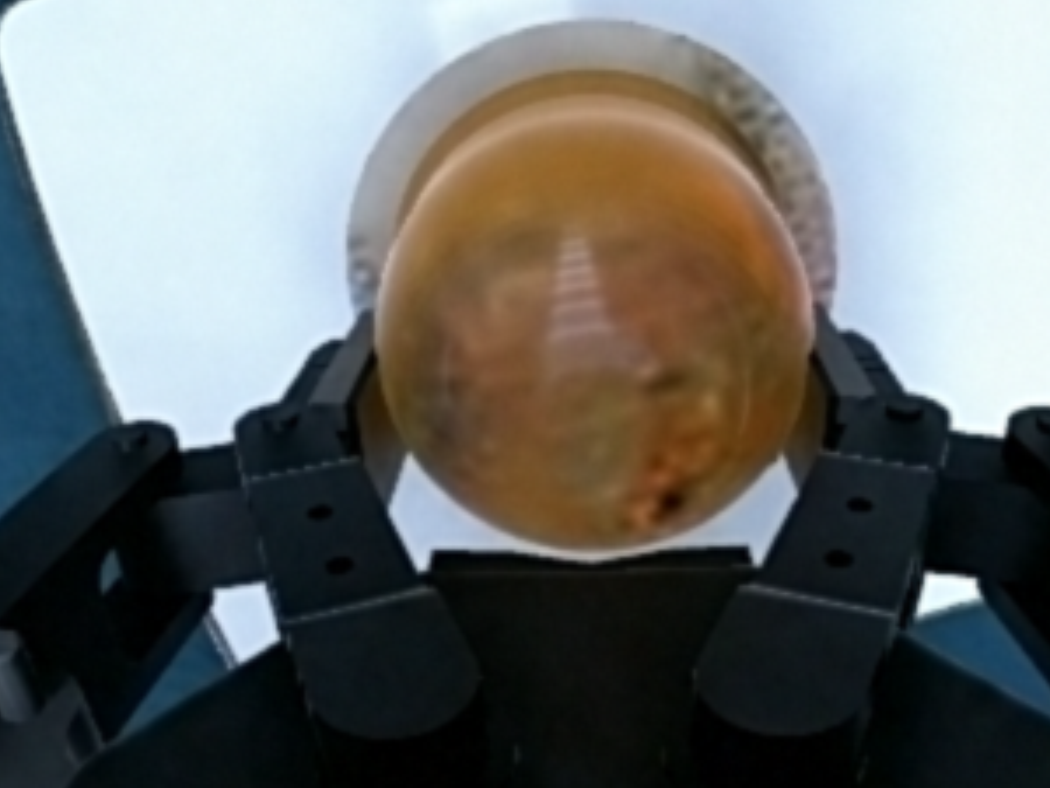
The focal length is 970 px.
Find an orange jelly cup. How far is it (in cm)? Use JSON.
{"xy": [519, 246], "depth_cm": 11.7}
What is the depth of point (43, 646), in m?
0.078
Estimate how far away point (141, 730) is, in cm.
6.4
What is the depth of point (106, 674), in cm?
8.8
